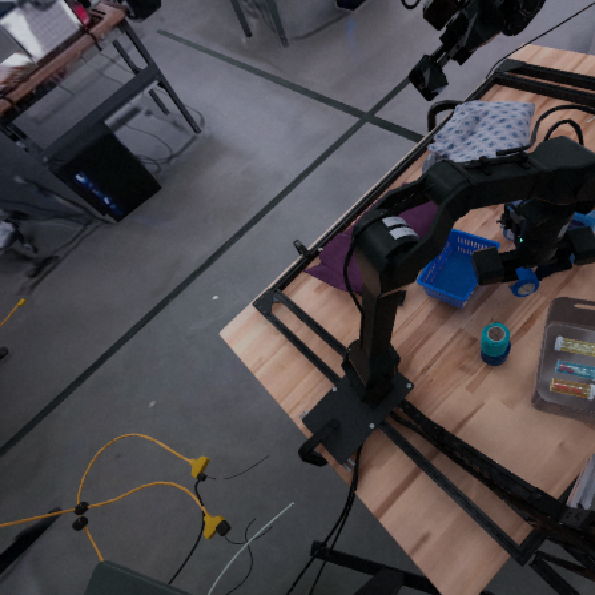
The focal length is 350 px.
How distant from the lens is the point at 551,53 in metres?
0.994

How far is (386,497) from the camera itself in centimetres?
56.3

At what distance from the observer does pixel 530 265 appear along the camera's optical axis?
0.513 m

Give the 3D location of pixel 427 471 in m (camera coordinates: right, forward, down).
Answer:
(0.234, 0.541, 0.312)

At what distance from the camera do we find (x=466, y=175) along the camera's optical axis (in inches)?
13.18

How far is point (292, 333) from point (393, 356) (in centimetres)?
32.0

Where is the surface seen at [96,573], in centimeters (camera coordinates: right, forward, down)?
(-32.5, 56.9, 46.9)

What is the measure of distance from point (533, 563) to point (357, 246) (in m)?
0.532

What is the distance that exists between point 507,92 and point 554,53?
0.597 ft

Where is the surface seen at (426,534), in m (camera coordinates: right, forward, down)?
(0.223, 0.507, 0.406)

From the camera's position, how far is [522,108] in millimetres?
845

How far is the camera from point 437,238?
1.127ft

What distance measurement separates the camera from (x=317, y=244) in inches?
36.69

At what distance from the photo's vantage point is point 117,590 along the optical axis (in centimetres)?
53.8

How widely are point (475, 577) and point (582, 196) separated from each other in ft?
1.856

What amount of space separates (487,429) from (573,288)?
0.336 metres

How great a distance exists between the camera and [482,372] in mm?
610
